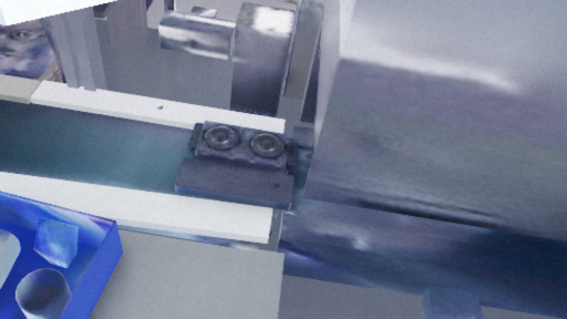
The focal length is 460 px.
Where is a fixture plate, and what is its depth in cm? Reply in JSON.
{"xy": [217, 182], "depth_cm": 60.8}
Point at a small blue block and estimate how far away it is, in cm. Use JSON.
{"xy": [58, 239], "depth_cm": 49.9}
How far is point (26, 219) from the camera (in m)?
0.54
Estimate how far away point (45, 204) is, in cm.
50.8
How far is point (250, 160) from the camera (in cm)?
63.1
